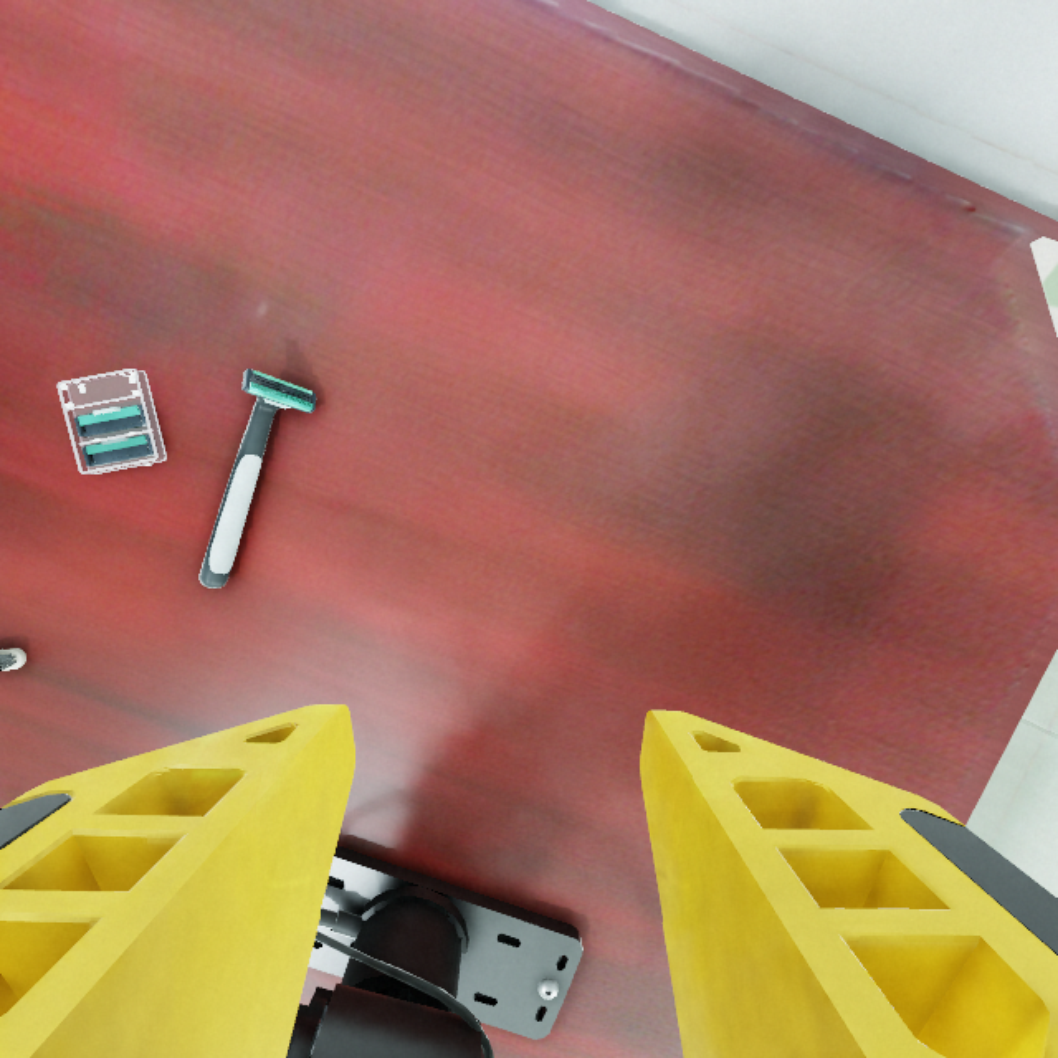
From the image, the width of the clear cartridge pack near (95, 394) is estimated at 46mm.
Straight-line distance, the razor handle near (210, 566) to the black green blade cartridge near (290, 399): 102mm.
